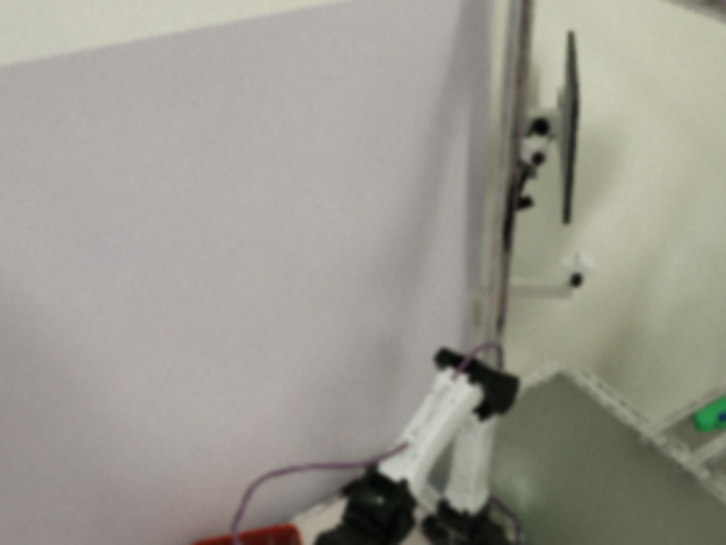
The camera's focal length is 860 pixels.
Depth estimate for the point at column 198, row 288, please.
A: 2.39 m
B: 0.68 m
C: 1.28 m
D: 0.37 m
C
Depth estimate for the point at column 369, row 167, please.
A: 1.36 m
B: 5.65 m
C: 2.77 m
A
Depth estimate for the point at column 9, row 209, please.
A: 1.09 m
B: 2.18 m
A
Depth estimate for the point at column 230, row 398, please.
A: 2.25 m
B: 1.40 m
B
